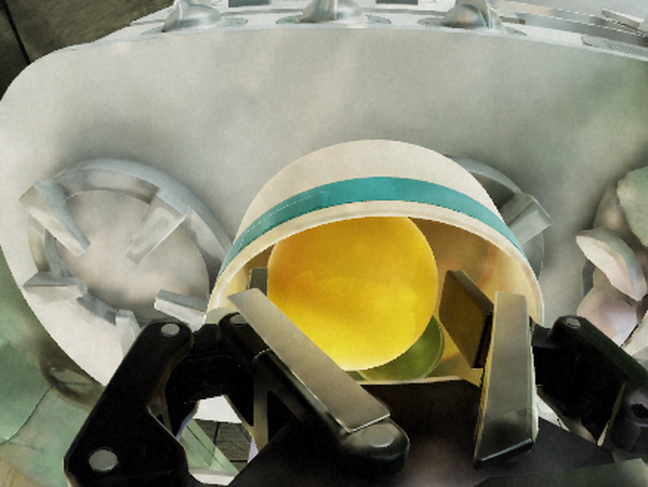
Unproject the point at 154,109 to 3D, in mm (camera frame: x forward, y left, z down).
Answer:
(192, 78, -63)

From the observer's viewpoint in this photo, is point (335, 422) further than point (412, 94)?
No

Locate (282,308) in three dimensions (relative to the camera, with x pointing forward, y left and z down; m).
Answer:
(0.150, 0.014, 0.022)

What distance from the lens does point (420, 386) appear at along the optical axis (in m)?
0.10

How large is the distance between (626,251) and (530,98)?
0.302ft

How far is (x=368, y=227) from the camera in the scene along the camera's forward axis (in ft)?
0.47

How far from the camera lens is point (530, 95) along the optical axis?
0.18 metres

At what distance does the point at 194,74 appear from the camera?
0.598 feet

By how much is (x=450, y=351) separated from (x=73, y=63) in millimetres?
228

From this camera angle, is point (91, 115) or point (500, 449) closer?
point (500, 449)

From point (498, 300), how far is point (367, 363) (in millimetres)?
52

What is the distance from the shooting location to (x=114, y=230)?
23.6 centimetres

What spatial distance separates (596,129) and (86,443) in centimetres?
23.4

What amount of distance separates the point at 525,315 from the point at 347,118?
0.12 metres

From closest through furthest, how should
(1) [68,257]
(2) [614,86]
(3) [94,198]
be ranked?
(2) [614,86], (3) [94,198], (1) [68,257]

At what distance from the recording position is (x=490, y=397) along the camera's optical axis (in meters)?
0.08

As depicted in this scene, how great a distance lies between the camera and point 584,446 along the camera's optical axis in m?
0.08

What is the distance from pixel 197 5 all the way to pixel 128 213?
118mm

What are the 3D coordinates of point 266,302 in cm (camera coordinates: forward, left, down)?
(11.4, 1.5, 1.5)

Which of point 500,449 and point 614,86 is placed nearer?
point 500,449

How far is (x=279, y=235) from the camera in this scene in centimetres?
12.6

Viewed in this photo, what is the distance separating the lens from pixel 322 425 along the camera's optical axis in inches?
3.08

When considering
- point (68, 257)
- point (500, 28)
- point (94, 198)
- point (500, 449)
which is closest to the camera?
point (500, 449)
